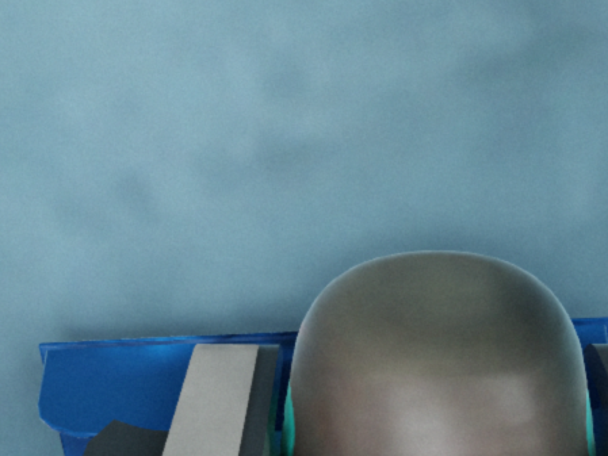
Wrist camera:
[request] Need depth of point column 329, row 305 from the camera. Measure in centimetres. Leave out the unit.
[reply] 7.7
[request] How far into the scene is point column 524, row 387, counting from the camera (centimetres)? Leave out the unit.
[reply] 7.0
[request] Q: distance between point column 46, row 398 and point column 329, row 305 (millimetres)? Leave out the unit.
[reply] 26
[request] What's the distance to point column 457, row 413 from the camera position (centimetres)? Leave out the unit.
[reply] 6.9
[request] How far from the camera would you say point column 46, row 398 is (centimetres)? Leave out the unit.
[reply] 8.8
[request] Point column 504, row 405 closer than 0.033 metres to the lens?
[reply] nope
